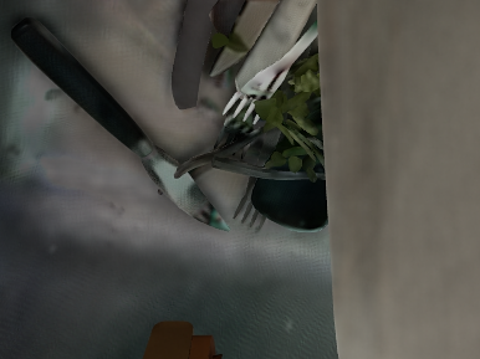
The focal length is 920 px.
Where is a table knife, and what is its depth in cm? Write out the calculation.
Location: (263, 50)
Edge pixels: (270, 17), (299, 34)
Size in the image = √((299 - 270)² + (34 - 17)²) = 34 px
Real size ≈ 1.8 cm
Depth = focal length × real size / size in the image = 920 × 1.8 / 34 = 48.7 cm
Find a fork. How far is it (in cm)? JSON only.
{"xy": [261, 90], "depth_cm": 51.0}
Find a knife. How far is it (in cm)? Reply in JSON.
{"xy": [71, 70], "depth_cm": 49.4}
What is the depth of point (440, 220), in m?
0.088
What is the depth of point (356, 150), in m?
0.084
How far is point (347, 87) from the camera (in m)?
0.080
